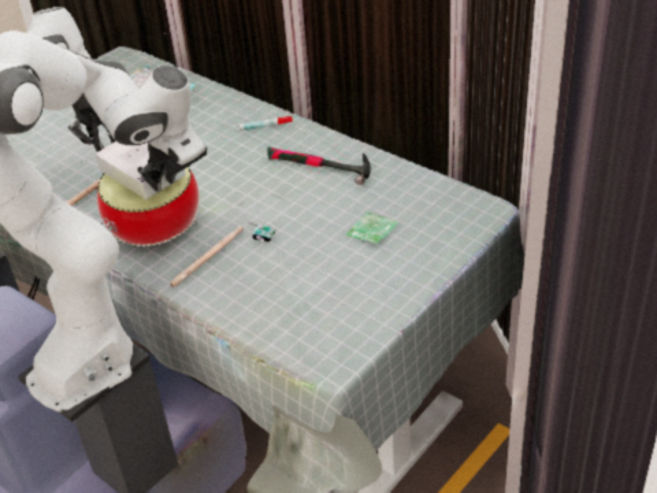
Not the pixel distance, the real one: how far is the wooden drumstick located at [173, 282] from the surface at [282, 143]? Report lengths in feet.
about 1.8ft
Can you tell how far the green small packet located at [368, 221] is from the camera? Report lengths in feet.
about 7.8ft
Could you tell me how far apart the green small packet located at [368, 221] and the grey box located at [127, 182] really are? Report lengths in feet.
about 1.8ft
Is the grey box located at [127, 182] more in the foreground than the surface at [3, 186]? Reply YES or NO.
NO
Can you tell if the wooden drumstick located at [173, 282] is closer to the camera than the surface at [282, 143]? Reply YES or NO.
YES
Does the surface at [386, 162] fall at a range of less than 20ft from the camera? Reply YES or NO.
YES
